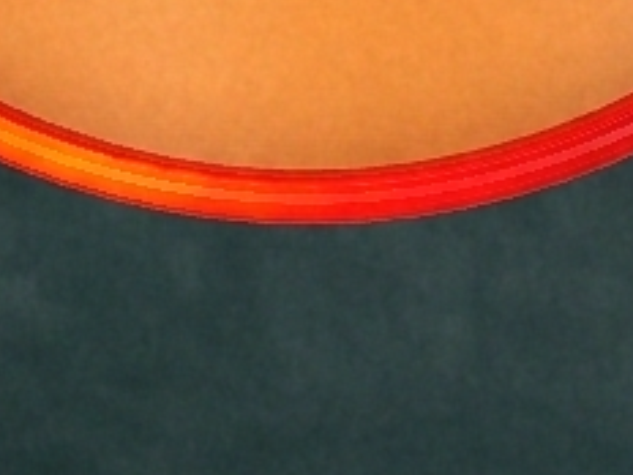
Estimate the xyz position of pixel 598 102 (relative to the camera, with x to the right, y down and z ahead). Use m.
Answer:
(0.022, -0.010, 0.126)

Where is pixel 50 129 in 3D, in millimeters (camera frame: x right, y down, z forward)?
(-20, -8, 122)

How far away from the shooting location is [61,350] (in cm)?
23.9

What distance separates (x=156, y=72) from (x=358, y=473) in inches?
5.11

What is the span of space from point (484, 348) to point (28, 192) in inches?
2.77

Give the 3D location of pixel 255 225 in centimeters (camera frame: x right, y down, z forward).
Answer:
(-0.9, -0.2, 23.8)

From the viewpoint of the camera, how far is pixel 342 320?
0.790ft

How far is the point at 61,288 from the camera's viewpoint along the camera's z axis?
23.8 centimetres

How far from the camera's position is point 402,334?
24.1 cm

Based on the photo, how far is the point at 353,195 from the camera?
0.399 ft

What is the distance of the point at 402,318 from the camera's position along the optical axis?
24.1cm

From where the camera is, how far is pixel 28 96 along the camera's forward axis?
12.4 centimetres

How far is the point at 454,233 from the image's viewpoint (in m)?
0.240

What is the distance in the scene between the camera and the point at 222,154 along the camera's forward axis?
0.125 m
